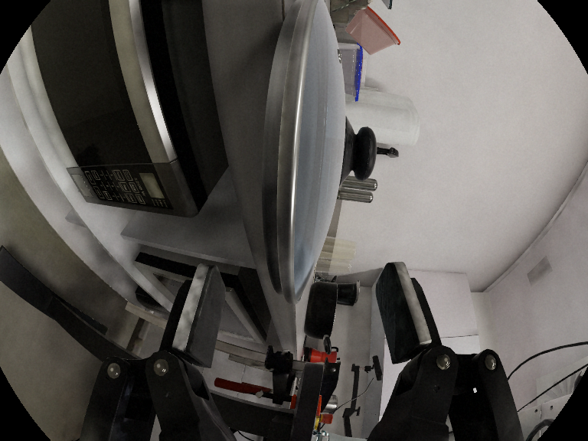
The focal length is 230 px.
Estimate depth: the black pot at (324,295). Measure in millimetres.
~796 millimetres
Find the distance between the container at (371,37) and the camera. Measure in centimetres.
~44.1 centimetres
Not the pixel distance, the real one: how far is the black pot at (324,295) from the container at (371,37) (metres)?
~0.852 metres
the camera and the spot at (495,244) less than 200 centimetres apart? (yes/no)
yes
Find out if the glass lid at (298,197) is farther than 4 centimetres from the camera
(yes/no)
yes
